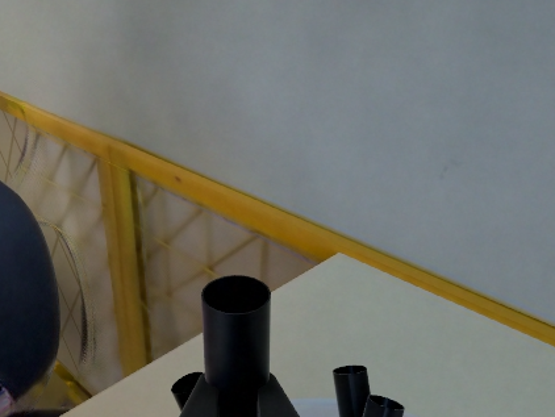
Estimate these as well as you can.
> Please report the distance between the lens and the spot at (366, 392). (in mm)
~188mm
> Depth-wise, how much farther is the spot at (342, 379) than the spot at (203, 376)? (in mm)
~88mm
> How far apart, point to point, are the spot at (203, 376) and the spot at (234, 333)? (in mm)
~16mm
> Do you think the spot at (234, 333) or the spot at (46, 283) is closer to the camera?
the spot at (234, 333)
